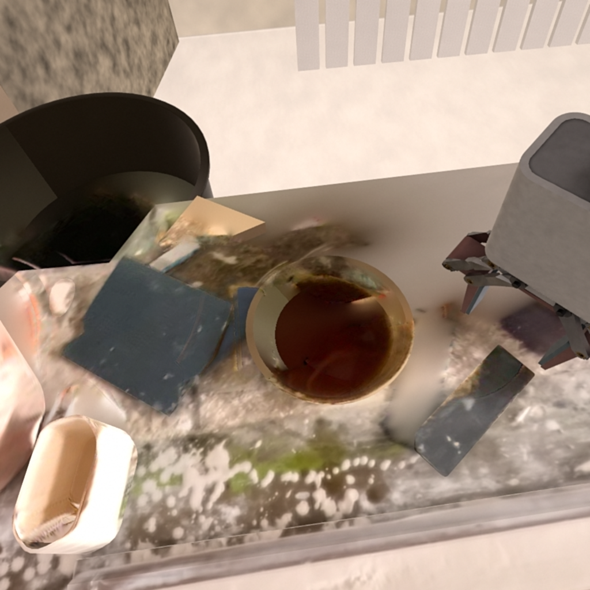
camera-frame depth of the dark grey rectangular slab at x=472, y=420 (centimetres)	43.0
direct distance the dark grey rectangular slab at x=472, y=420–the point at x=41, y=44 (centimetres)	146.7
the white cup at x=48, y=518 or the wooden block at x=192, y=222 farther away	wooden block
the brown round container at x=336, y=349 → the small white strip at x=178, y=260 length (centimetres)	23.1
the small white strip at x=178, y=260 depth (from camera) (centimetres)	54.6
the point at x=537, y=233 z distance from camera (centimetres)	20.8
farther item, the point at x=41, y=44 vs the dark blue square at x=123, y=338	point at x=41, y=44
